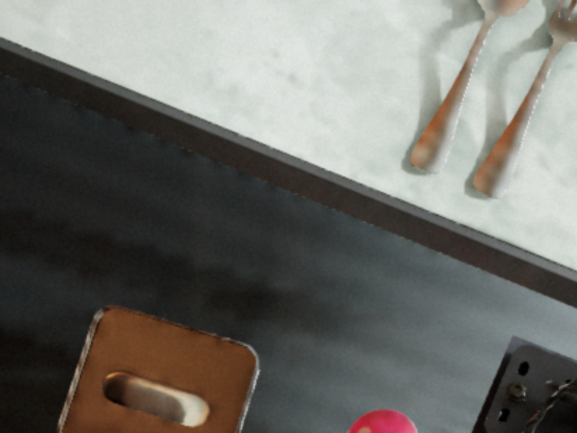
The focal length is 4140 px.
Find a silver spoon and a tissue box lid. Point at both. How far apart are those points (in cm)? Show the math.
Silver spoon: pixel (426, 147), depth ~ 268.5 cm
Tissue box lid: pixel (207, 372), depth ~ 286.7 cm
Difference in the image plane ~ 20.0 cm
Depth difference = 286.7 - 268.5 = 18.2 cm
Total distance = sqrt(difference in the image plane**2 + depth difference**2) = sqrt(20.0**2 + 18.2**2) = 27.0 cm
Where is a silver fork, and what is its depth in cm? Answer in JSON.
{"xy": [495, 180], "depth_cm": 267.7}
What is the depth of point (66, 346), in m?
2.960
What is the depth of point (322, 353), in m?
2.968
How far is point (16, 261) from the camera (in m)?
2.985
